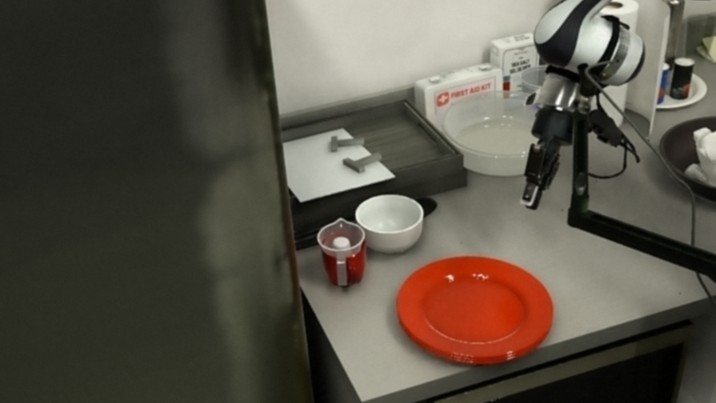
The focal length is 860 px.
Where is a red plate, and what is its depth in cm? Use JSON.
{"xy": [516, 304], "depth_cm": 147.9}
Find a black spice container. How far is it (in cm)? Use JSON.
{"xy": [679, 71], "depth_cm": 198.7}
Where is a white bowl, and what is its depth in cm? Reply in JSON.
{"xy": [388, 235], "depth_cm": 159.3}
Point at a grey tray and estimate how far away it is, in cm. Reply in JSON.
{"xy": [431, 174], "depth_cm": 177.7}
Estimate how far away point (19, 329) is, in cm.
116.6
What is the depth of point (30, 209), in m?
1.079
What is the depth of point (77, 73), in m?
1.008
